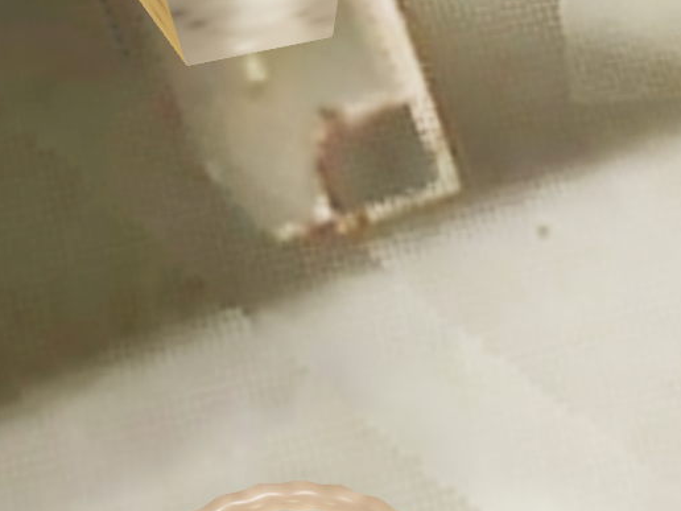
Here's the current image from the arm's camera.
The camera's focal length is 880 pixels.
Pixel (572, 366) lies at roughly 14 cm from the camera.
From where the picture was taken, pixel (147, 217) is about 14 cm away.
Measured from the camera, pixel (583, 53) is 14 cm away.
